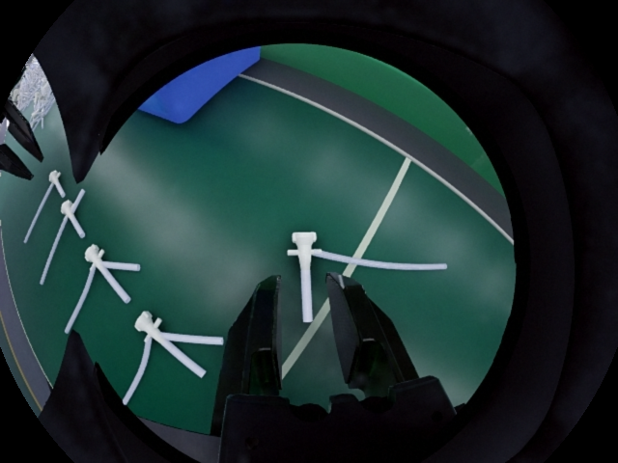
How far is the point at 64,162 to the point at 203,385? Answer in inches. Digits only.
10.8
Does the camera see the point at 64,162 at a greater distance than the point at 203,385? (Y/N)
Y
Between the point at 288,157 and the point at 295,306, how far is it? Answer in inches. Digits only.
3.9
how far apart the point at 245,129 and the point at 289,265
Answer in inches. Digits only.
4.3
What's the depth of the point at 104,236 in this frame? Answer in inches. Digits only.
4.8
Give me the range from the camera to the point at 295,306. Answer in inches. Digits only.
4.8
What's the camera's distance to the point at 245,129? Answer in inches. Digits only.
6.2
